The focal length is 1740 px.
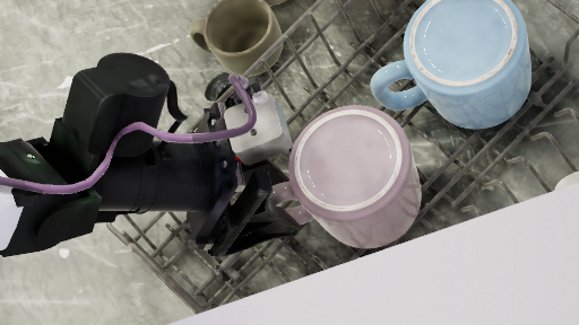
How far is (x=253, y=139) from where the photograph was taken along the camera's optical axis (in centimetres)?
131.9

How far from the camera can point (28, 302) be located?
1560 mm

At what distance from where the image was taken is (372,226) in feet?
4.664

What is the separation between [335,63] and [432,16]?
150mm

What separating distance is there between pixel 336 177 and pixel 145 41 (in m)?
0.315

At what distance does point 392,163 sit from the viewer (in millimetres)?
1411

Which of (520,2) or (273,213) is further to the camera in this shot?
(520,2)

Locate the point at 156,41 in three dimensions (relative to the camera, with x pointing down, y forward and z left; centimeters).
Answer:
(-11.5, 164.6, 12.6)

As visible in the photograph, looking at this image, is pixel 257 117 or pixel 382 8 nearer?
pixel 257 117

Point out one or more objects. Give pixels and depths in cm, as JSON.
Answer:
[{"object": "grey wire dish rack", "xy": [547, 108], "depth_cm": 148.9}, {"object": "light blue mug", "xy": [452, 49], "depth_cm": 144.0}, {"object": "mauve cup", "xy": [376, 205], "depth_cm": 139.9}]

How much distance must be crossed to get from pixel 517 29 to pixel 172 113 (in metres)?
0.306

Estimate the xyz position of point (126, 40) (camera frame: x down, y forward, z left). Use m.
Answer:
(-0.117, 1.656, 0.156)

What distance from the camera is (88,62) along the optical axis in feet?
5.434

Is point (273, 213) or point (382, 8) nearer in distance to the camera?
point (273, 213)

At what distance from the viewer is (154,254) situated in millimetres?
1533

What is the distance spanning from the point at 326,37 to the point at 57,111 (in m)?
0.266

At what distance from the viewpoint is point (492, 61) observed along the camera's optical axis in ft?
4.677

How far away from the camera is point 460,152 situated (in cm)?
149.4
